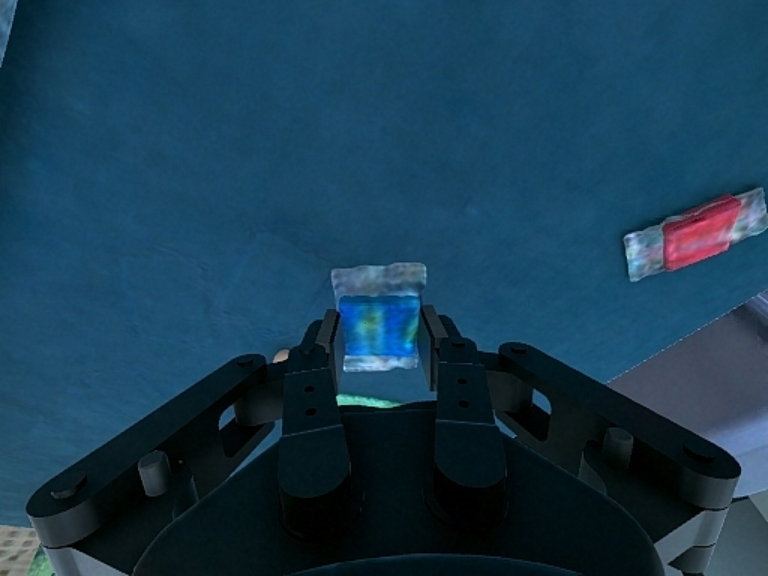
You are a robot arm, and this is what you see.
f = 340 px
side shift to align with the red wrapped candy seen at (741, 219): right by 206 mm
TCP to the red wrapped candy seen at (741, 219) along tool axis: 49 mm
fingers-to-red wrapped candy seen at (741, 219) vertical offset, tool frame: up by 43 mm
